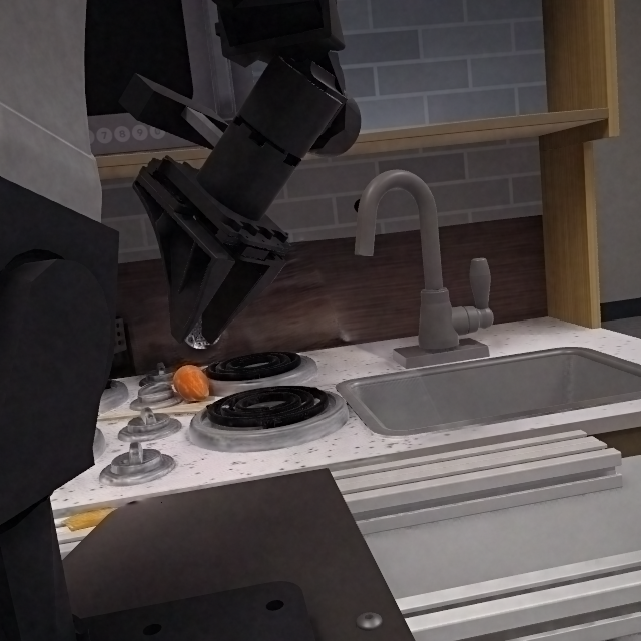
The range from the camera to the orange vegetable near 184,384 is 0.658 m.
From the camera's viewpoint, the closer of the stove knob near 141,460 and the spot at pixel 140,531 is the spot at pixel 140,531.
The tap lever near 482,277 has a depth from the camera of 0.721 m.
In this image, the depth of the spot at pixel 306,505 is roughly 0.329 m.
